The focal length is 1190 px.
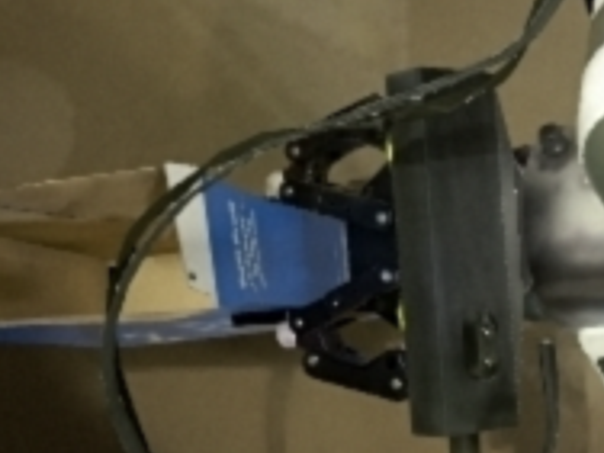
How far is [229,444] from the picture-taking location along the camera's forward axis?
29.57 inches

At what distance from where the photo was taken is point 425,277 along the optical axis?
418 mm

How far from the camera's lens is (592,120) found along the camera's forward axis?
35.5cm

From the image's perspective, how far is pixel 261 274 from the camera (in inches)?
20.53

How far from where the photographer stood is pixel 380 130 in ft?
1.187

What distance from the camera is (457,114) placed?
42.6 cm

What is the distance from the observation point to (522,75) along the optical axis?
68.7 cm

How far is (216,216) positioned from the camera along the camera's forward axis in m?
0.487
